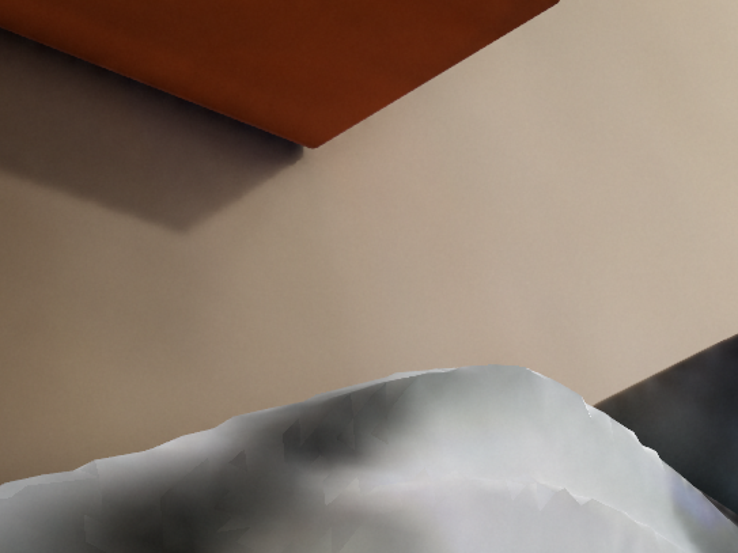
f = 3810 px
Measure how far the surface at 485,387 and the surface at 383,406 are from each other. -> Straight line: 0.9 centimetres.
What distance separates the surface at 200,44 from the camera? -> Estimated at 32.9 centimetres.
Need to know the nearer one: the surface at 354,80 or the surface at 383,406. -> The surface at 383,406, it seems.
Estimate depth: the surface at 487,37. -> About 34.0 centimetres from the camera.
I'd like the distance from the camera to the surface at 363,391. -> 28.0 centimetres.
